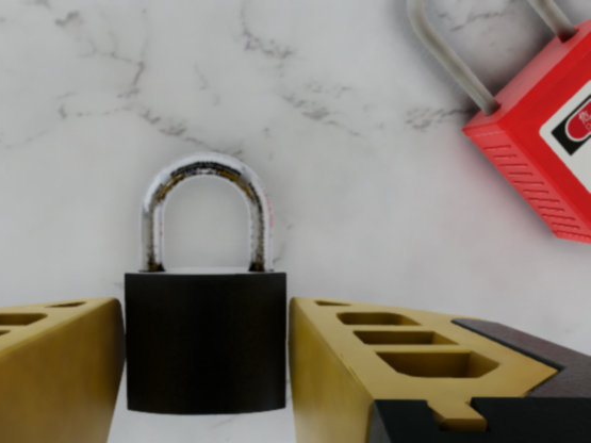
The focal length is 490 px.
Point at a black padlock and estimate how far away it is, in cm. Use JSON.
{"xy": [226, 329], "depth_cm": 9.3}
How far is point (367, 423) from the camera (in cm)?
3.8
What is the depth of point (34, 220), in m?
0.141
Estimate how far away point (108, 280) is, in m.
0.144
